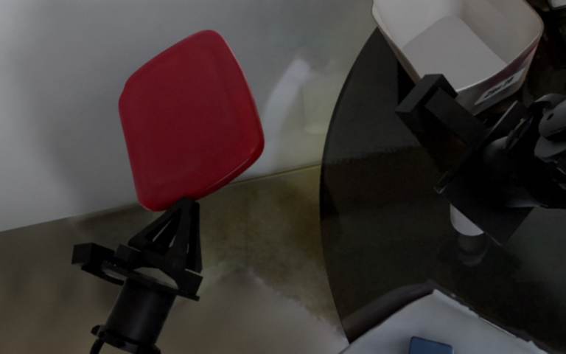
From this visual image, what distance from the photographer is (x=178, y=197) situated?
1.678ft

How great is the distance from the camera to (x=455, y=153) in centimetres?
62.4

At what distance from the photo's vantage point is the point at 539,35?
52.2 cm

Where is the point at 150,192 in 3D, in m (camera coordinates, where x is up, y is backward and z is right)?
(-0.018, -0.527, -0.156)

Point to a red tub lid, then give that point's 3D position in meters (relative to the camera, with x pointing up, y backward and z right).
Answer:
(188, 88), at (0.112, -0.572, -0.121)

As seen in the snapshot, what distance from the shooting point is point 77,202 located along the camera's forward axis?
1.801 metres

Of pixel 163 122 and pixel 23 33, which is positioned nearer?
pixel 163 122

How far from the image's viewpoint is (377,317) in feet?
1.899

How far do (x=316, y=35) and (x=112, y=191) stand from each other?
1.091 m

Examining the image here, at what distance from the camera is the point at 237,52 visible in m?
1.043

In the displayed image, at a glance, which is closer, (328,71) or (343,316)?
(343,316)

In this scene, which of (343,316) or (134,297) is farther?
(343,316)

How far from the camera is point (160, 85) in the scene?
1.927 feet

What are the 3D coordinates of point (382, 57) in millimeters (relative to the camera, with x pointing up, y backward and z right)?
(195, -728, 161)

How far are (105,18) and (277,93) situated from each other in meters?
0.458

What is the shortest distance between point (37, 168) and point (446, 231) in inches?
55.13

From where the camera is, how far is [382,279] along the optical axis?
59.5 cm

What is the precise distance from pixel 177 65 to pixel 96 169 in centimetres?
108.9
